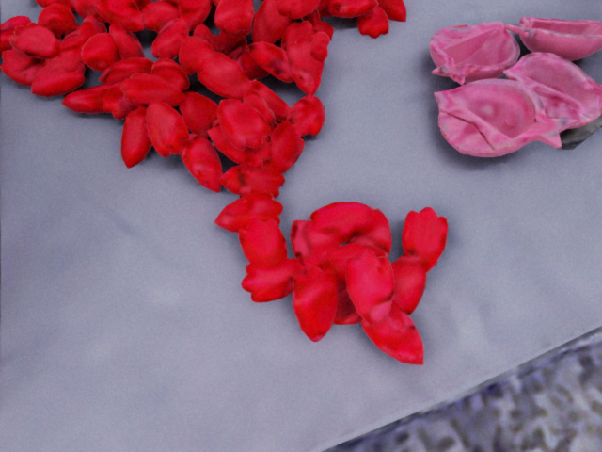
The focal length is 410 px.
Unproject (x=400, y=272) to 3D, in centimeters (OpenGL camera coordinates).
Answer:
(2.8, -1.3, -11.3)

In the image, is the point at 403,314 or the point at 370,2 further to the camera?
the point at 370,2

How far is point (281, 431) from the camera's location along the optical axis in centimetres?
10.1

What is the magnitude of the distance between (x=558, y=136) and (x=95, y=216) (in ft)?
0.467

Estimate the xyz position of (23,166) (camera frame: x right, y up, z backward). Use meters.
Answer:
(-0.093, 0.020, -0.136)

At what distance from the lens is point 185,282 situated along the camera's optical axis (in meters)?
0.118

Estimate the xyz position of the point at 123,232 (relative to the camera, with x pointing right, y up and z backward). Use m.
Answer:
(-0.055, -0.002, -0.125)

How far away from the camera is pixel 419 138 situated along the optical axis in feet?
0.472

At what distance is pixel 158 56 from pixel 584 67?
0.543ft

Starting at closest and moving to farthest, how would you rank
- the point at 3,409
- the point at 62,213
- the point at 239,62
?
the point at 3,409 → the point at 62,213 → the point at 239,62

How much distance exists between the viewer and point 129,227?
12.6 centimetres

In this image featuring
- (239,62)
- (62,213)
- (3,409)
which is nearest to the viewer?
(3,409)

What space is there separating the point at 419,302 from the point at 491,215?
3.9cm

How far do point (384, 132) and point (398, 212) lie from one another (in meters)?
0.033

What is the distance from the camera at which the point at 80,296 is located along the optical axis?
11.6 centimetres

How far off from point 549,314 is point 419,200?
0.050 m

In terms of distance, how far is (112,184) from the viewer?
0.437 ft

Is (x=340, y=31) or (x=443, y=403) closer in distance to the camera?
(x=443, y=403)

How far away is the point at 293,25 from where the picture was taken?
15.5 cm

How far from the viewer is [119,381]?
10.6 centimetres

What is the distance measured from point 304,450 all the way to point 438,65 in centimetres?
13.1

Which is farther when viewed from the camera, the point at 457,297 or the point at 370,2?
the point at 370,2

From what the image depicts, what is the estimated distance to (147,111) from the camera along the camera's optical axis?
0.128 m
